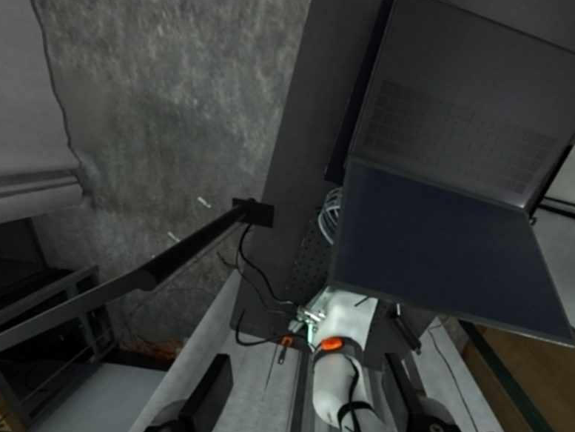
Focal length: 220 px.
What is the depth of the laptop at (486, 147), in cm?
30.2
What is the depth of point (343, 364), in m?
0.476
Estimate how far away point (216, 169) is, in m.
1.466
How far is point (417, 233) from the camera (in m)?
0.323
